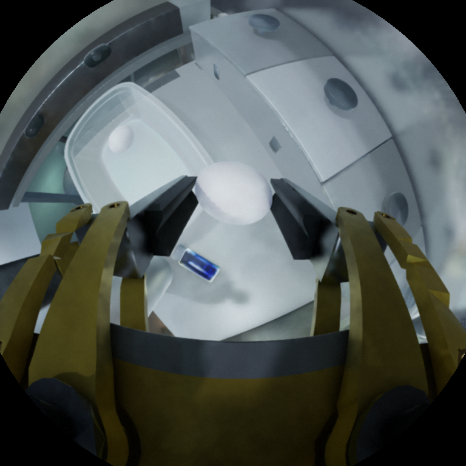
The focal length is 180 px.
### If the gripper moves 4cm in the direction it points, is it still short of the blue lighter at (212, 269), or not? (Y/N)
Y

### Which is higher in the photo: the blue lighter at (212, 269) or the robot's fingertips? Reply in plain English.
The robot's fingertips are higher in the photo.

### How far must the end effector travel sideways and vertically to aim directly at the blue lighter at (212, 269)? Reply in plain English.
In the plane at right angles to the fingers, the tool must move to align with the blue lighter at (212, 269) by 3.2cm left and 14.4cm down.

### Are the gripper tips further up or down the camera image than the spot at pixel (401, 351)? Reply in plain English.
The gripper tips are further up in the camera image.

